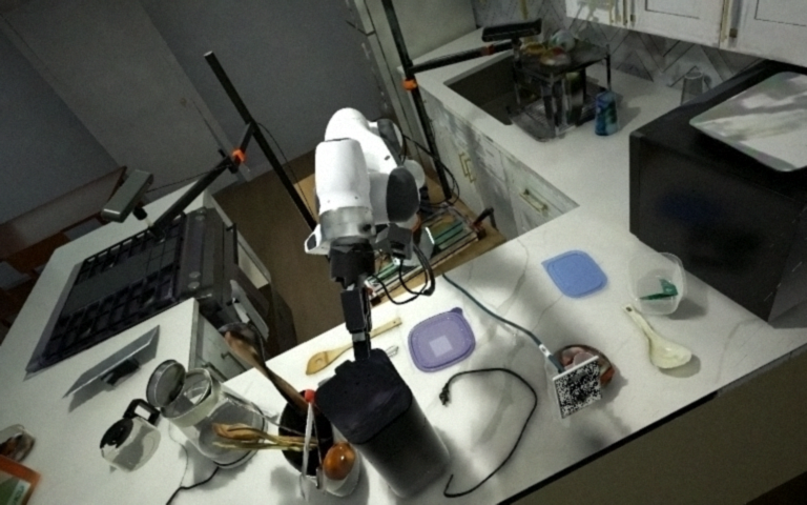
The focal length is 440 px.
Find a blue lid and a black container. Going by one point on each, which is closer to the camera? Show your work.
Blue lid: at (577, 266), depth ≈ 117.5 cm
Black container: at (368, 398), depth ≈ 70.6 cm
Comparison: 70.6 < 117.5
Closer: black container
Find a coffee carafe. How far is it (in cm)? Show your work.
Pixel: (132, 439)
Edge pixels: (114, 422), (154, 452)
Apparent size = √((154 - 114)² + (452 - 422)²) = 50 px
True size ≈ 13.5 cm
Depth = focal length · true size / apparent size = 440 · 13.5 / 50 = 118.8 cm
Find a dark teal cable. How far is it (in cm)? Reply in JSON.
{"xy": [544, 349], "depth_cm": 79.4}
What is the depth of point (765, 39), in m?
0.926
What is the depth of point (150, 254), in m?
2.015
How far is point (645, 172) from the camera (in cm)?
100.1
